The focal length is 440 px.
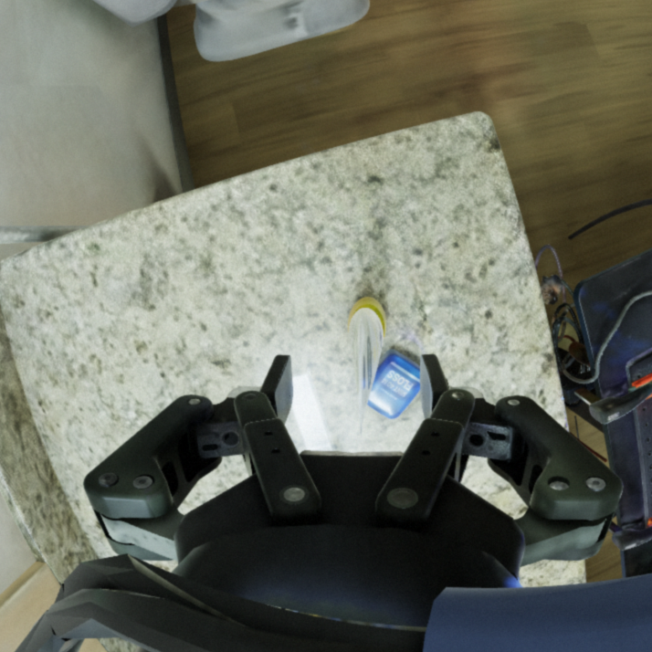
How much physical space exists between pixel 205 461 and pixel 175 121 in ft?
3.985

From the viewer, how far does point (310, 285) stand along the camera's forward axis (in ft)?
1.233

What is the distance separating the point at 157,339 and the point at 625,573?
2.538 ft

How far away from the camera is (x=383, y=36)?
3.560ft

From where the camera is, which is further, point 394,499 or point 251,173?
point 251,173

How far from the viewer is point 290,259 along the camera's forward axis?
373mm

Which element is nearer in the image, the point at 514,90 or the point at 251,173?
the point at 251,173

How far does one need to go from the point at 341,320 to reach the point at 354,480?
0.270m

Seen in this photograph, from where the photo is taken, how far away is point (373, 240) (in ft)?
1.199

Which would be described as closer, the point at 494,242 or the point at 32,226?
the point at 494,242

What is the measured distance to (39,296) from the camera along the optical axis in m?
0.401

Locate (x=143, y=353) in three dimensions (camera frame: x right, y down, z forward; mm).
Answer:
(-173, 32, 399)

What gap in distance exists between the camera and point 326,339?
15.07 inches

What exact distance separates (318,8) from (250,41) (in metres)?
0.224

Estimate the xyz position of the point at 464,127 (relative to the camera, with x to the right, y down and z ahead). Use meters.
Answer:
(0.121, -0.171, 0.342)

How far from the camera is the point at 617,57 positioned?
3.355ft

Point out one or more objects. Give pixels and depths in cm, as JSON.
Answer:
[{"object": "white tube", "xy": [362, 345], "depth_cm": 22.8}]

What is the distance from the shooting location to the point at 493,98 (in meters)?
1.092
